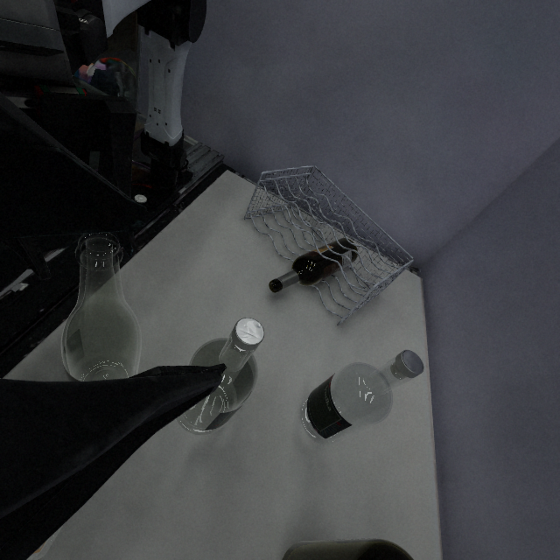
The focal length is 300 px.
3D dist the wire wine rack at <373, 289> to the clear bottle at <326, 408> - 25.5 centimeters
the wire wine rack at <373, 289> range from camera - 60.7 centimeters
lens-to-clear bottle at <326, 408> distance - 46.2 centimeters
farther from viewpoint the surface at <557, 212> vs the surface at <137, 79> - the surface at <137, 79>
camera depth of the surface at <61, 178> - 11.4 centimeters
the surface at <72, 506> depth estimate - 8.2 centimeters
